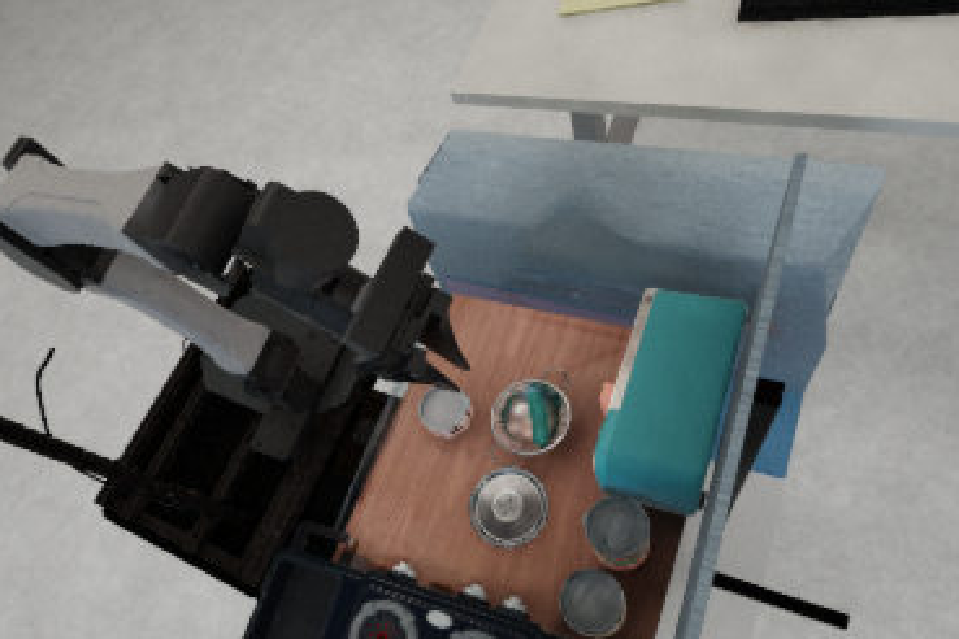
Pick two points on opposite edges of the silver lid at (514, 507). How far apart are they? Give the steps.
Real span ≈ 9.9 cm
Edges: (468, 507), (547, 507)
Span in the image = 547 - 468 = 79 px
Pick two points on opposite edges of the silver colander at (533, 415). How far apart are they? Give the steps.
Real span ≈ 10.0 cm
Edges: (491, 428), (568, 406)
Span in the image = √((568 - 491)² + (428 - 406)²) = 80 px
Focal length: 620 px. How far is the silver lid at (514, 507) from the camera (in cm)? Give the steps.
Distance from the camera = focal length × real span / span in the image = 620 × 9.9 / 79 = 77.7 cm
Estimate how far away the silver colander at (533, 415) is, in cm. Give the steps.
Distance from the camera = focal length × real span / span in the image = 620 × 10.0 / 80 = 77.5 cm
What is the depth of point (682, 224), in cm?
77.6
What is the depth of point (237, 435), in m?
1.003
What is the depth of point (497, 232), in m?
0.896
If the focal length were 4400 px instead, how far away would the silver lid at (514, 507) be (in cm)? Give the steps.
Distance from the camera = focal length × real span / span in the image = 4400 × 9.9 / 79 = 551.4 cm
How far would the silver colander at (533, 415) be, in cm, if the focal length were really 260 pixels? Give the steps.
Distance from the camera = focal length × real span / span in the image = 260 × 10.0 / 80 = 32.5 cm
